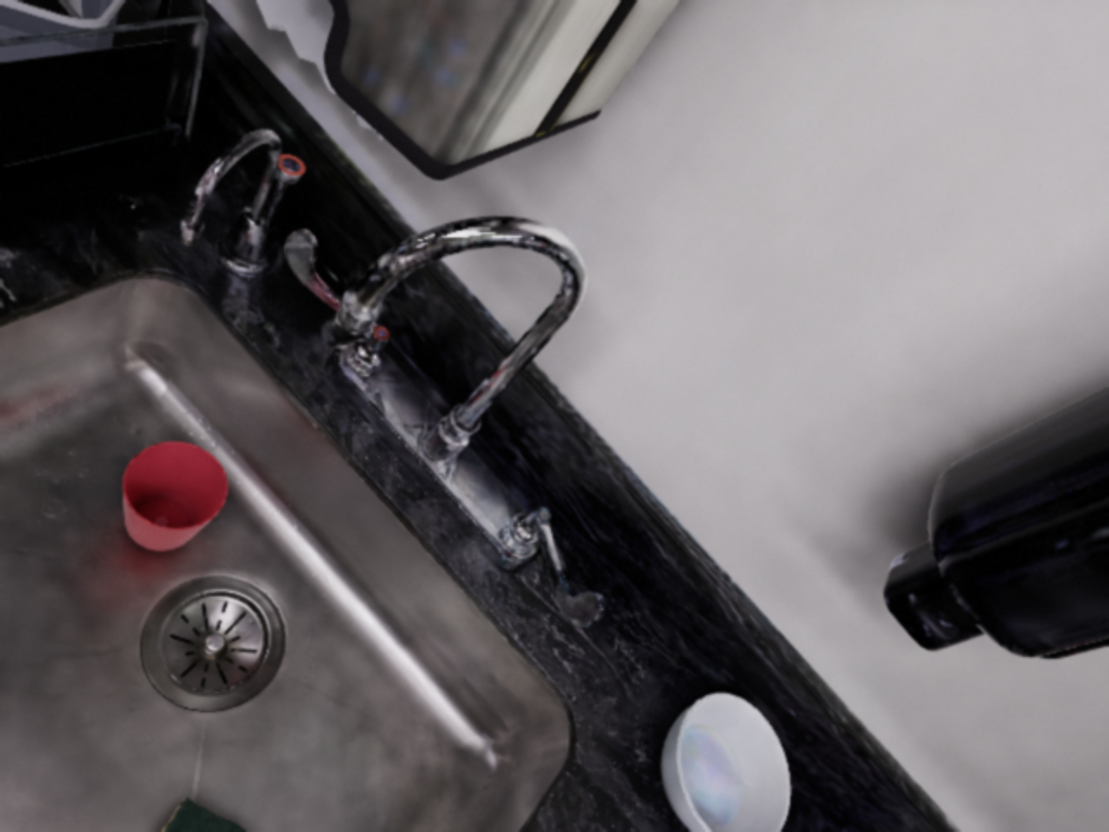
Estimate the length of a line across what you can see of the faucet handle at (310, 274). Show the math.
Actual span: about 6.0 cm
Opposite edges: (293, 232), (321, 299)
Span in the image = sqrt((321 - 293)^2 + (299 - 232)^2) = 73 px
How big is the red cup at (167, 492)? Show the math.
Actual span: about 9.1 cm
Opposite edges: (128, 532), (208, 452)
Span in the image = sqrt((208 - 128)^2 + (532 - 452)^2) = 113 px
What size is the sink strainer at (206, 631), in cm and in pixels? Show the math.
Actual span: about 8.1 cm
Opposite edges: (191, 601), (233, 685)
Span in the image = sqrt((233 - 191)^2 + (685 - 601)^2) = 94 px
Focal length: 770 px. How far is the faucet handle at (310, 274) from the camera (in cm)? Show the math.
Distance from the camera = focal length * actual span / span in the image = 770 * 6.0 / 73 = 63.3 cm
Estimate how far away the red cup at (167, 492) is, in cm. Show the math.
Distance from the camera = focal length * actual span / span in the image = 770 * 9.1 / 113 = 62.0 cm
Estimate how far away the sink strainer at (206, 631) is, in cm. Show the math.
Distance from the camera = focal length * actual span / span in the image = 770 * 8.1 / 94 = 66.4 cm
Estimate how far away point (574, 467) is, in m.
0.665
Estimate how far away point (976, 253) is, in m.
0.430
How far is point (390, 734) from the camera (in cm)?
68.8
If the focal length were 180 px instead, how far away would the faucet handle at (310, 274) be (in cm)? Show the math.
Distance from the camera = focal length * actual span / span in the image = 180 * 6.0 / 73 = 14.8 cm
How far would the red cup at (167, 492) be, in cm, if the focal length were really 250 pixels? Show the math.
Distance from the camera = focal length * actual span / span in the image = 250 * 9.1 / 113 = 20.1 cm
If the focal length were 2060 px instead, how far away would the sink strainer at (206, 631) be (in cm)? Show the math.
Distance from the camera = focal length * actual span / span in the image = 2060 * 8.1 / 94 = 177.5 cm
